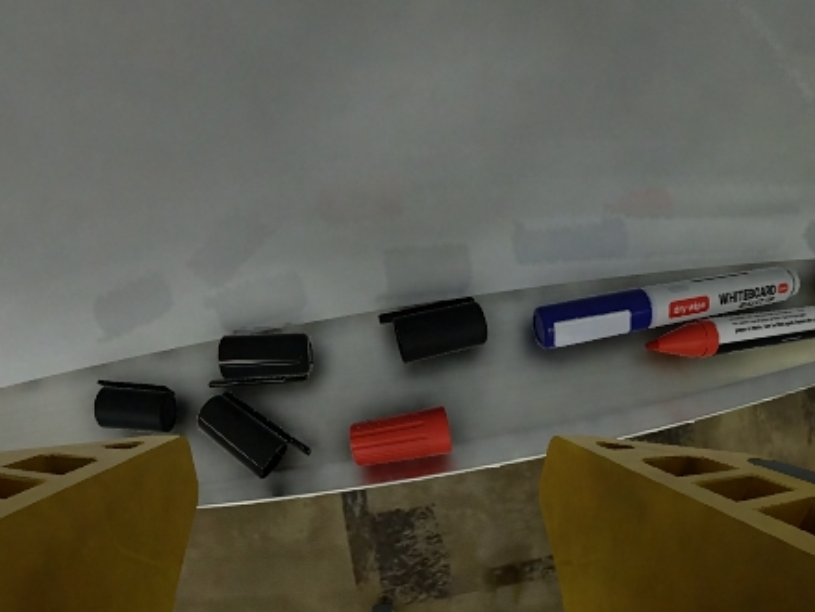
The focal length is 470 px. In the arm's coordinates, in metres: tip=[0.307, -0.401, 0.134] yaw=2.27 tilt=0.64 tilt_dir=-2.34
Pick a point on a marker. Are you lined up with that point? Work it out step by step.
Marker: pixel (712, 344)
Where the gripper would land if lowered vertically: (382, 465)
Offset right in the picture ≈ 0.129 m
Offset up in the picture ≈ 0.040 m
Picture right, in the arm's axes = (cos(yaw), sin(yaw)) = (cos(2.27), sin(2.27)) = (-0.644, 0.765)
Picture up, in the arm's axes = (-sin(yaw), cos(yaw)) = (-0.765, -0.644)
Move = offset right × picture right + offset up × picture up = 0.129 × (-0.644, 0.765) + 0.040 × (-0.765, -0.644) = (-0.114, 0.073) m
Target = tip + move = (0.307, -0.401) + (-0.114, 0.073) = (0.193, -0.328) m
Length of the move = √((-0.114)² + 0.073²) = 0.135 m
Lined up (within 0.02 m)? 0.135 ≥ 0.02, so no
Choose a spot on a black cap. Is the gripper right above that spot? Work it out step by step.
Black cap: pixel (156, 410)
Where the gripper would land if lowered vertically: (382, 465)
Offset right in the picture ≈ -0.081 m
Offset up in the picture ≈ 0.017 m
Picture right, in the arm's axes = (cos(yaw), sin(yaw)) = (cos(2.27), sin(2.27)) = (-0.644, 0.765)
Picture up, in the arm's axes = (-sin(yaw), cos(yaw)) = (-0.765, -0.644)
Move = offset right × picture right + offset up × picture up = -0.081 × (-0.644, 0.765) + 0.017 × (-0.765, -0.644) = (0.039, -0.073) m
Target = tip + move = (0.307, -0.401) + (0.039, -0.073) = (0.346, -0.474) m
Length of the move = √(0.039² + (-0.073)²) = 0.083 m
Lined up (within 0.02 m)? 0.083 ≥ 0.02, so no
